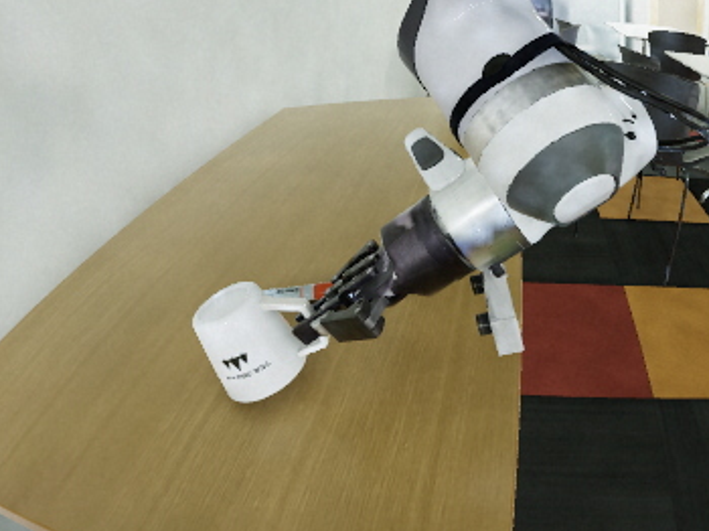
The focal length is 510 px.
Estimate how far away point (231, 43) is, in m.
1.30
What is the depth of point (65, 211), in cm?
80.2
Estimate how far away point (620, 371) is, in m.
1.48
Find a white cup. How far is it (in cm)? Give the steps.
Pixel: (248, 367)
Edges: (212, 362), (311, 304)
Size in the image = √((311 − 212)² + (362 − 304)²) = 115 px
True size ≈ 11.1 cm
Depth = focal length × true size / size in the image = 510 × 11.1 / 115 = 49.2 cm
